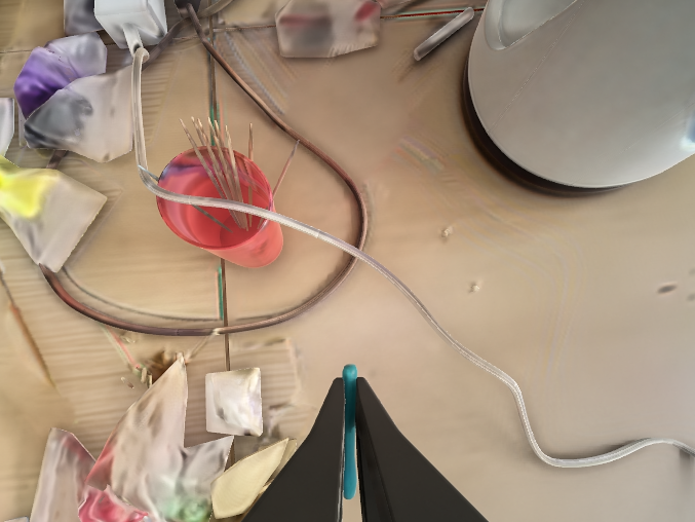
[request] Looking at this photo, is pixel (475,127) or the clear plastic bag located at (98,519) farther from where the picture was taken?
[reply] pixel (475,127)
[request] Looking at this photo, is pixel (465,86) or pixel (285,223) farther from where the picture was taken?
[reply] pixel (465,86)
[request] Looking at this photo, is pixel (305,308) or pixel (473,356) farther from where the picture was taken?
[reply] pixel (305,308)
[request] Looking at this photo, is pixel (99,159) or pixel (234,479) farther from where the picture was taken?
[reply] pixel (99,159)
[request] Roughly how far is the clear plastic bag located at (98,519) from pixel (473,356) in the actual scene (centimeters)? Roughly is fine. Number only.
[reply] 21
